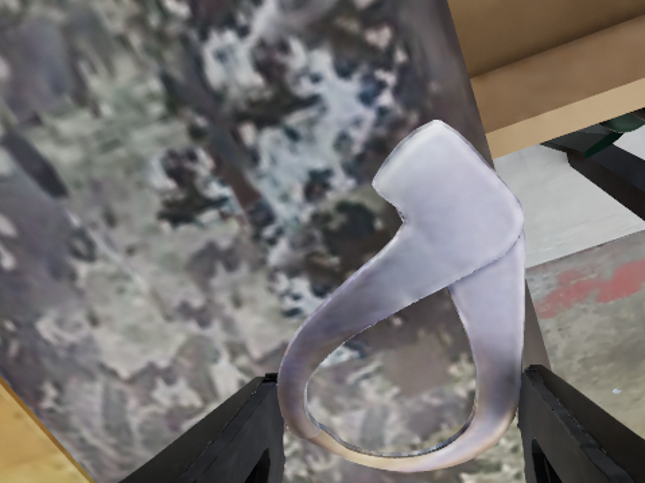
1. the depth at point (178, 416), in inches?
5.9
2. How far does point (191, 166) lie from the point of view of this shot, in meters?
0.116
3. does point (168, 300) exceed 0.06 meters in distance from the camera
yep
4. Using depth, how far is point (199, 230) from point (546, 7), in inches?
8.5
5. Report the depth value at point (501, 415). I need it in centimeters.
9.3
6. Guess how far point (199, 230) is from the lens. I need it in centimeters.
12.3
